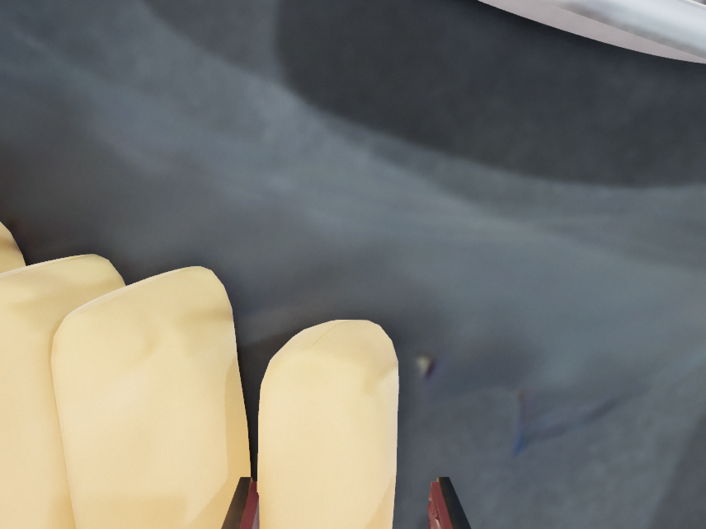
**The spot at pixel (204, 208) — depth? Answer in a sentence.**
That's 7.2 in.

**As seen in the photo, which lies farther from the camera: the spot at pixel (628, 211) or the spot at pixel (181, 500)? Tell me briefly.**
Looks like the spot at pixel (628, 211).

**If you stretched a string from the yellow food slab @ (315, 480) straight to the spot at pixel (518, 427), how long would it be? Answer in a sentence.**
They're about 3.3 in apart.

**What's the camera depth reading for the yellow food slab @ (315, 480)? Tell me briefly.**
Somewhere near 6.3 in.

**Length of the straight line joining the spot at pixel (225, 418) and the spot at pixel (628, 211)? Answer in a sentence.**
It's about 5.7 in.

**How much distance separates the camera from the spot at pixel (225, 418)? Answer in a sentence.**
It's about 6.9 in away.

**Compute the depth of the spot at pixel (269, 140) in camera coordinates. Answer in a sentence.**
The depth is 7.1 in.

